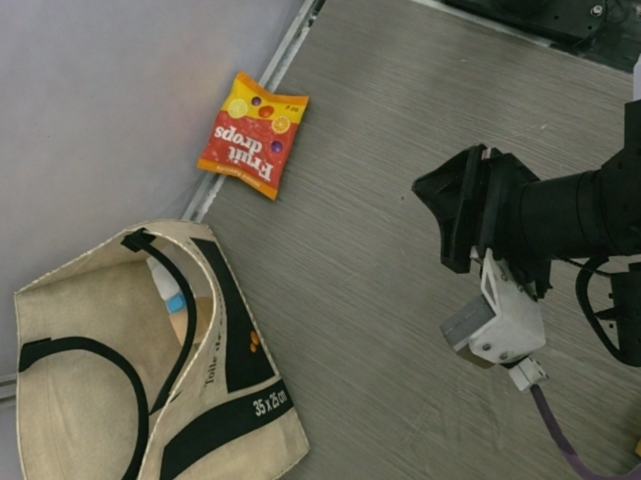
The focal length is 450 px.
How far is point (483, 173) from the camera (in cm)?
34.2
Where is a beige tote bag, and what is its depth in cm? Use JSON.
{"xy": [177, 404], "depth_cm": 43.9}
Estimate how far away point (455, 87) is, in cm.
60.7
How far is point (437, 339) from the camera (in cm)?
56.7
